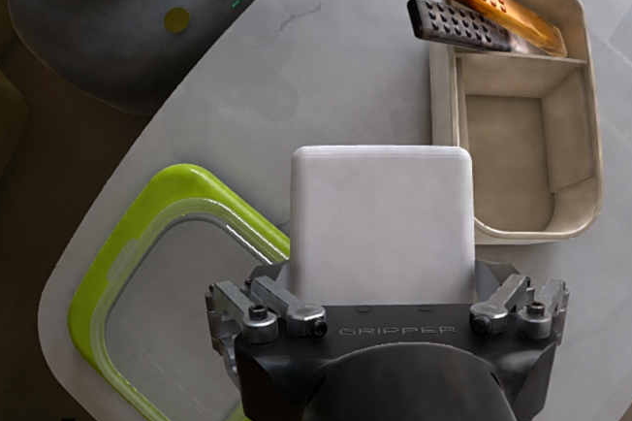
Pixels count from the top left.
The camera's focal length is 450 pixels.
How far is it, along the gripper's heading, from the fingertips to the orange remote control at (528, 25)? 14.1 cm
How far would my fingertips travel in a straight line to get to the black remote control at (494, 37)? 21.5 cm
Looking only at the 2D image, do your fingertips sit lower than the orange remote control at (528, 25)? yes
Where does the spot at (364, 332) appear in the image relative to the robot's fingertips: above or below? below
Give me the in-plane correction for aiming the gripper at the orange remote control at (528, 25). right: 12.9 cm and up: 16.0 cm
